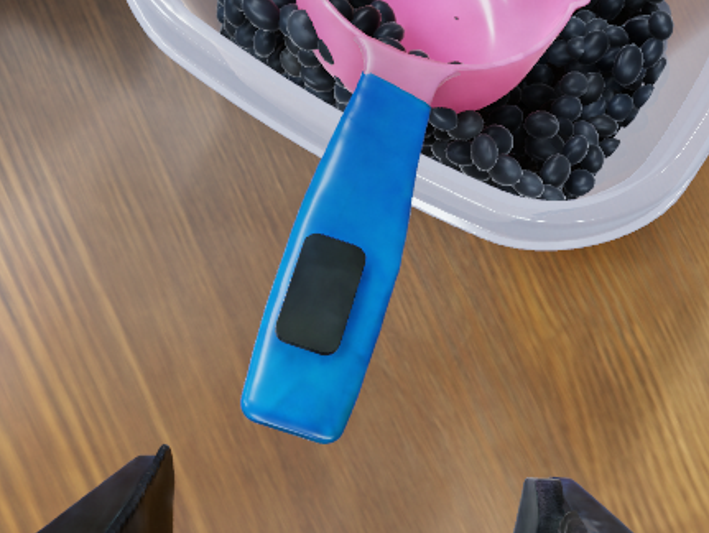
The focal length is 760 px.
sensor-to-point (497, 510) distance:
9.6 inches
closer to camera (point (347, 359) vs point (2, 32)):
Point (347, 359)
depth of point (535, 165):
9.1 inches
lens-to-point (341, 453) distance:
9.6 inches
spatial distance point (341, 453) to point (347, 359):
3.8 inches
camera range to point (444, 83):
7.6 inches
3D dist point (78, 351) to point (535, 165):
6.2 inches
point (78, 351) depth from viewpoint:
9.8 inches
